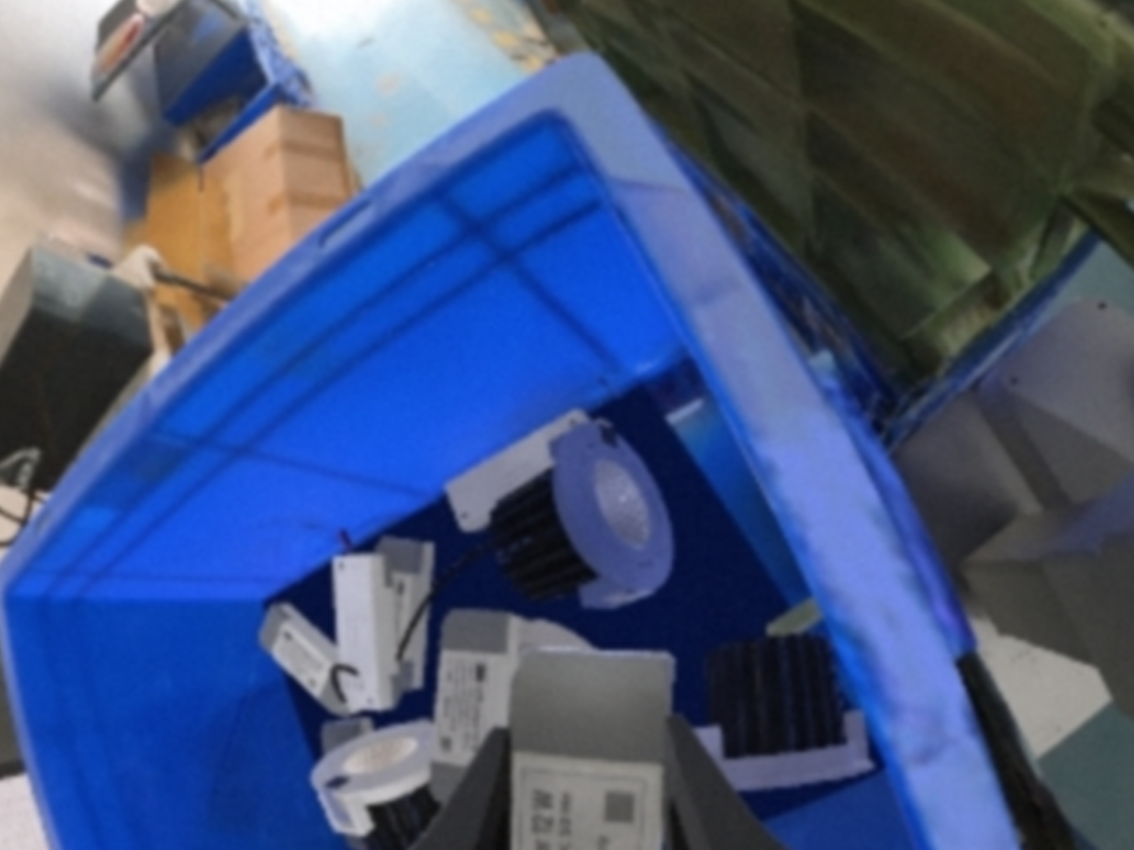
Let's figure out how wide the led light at <558, 550> is. A rough figure will do. Answer: Roughly 9 cm.
From the camera, how far is the led light at <558, 550>? A rough figure will do. Answer: Roughly 29 cm.
